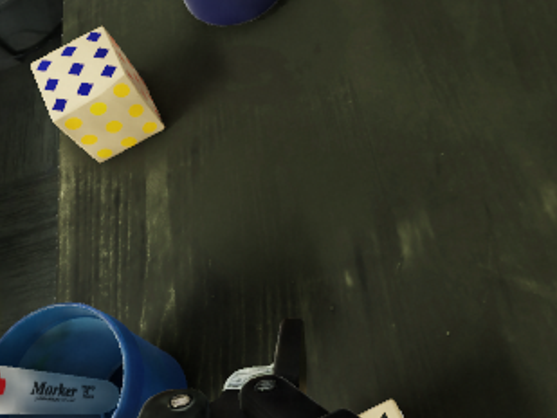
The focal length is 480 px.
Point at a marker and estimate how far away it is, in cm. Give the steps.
Position in the image: (56, 399)
Edges: (52, 373), (52, 413)
Span in the image = 413 - 373 = 40 px
True span: about 2.0 cm
Depth = focal length * true span / span in the image = 480 * 2.0 / 40 = 24.0 cm
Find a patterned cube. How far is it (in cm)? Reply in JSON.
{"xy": [100, 96], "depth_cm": 31.1}
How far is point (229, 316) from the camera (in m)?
0.297
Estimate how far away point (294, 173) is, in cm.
32.5
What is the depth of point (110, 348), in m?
0.280
